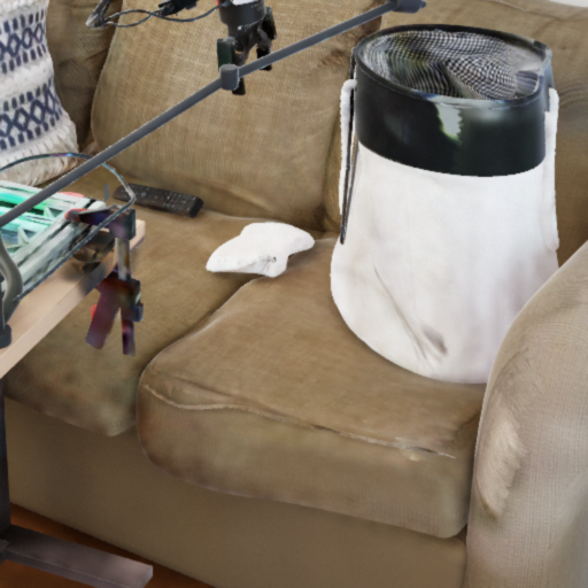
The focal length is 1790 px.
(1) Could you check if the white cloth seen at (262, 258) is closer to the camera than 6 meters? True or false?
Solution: true
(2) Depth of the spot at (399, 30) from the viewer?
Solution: 2.86 meters
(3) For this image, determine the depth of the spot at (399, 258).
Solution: 2.70 meters
